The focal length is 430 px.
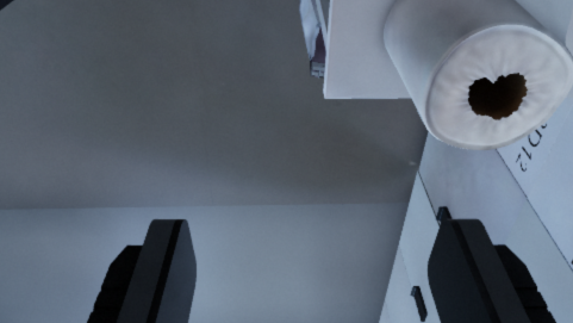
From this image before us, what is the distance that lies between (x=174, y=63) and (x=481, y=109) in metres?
1.034

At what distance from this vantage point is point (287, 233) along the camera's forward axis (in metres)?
1.672

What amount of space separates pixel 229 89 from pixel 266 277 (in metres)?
0.924

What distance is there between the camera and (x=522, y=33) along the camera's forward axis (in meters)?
0.252

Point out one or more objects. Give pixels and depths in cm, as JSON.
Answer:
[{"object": "hanging pouch", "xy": [312, 18], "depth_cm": 54.6}, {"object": "toilet paper roll", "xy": [459, 82], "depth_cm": 27.1}]

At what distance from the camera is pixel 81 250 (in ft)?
5.630

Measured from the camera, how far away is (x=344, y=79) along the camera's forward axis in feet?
1.273

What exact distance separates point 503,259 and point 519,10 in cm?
23.6

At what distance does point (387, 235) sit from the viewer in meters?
1.694

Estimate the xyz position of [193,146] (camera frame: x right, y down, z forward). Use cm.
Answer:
(-29.9, -5.1, 139.0)

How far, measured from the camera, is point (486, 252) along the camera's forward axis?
85mm

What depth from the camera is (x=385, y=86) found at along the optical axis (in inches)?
15.50

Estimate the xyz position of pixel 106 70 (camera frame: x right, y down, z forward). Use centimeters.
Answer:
(-50.7, -25.6, 121.2)

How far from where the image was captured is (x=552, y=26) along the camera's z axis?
0.269 metres

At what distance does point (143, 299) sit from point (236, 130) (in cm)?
129.0
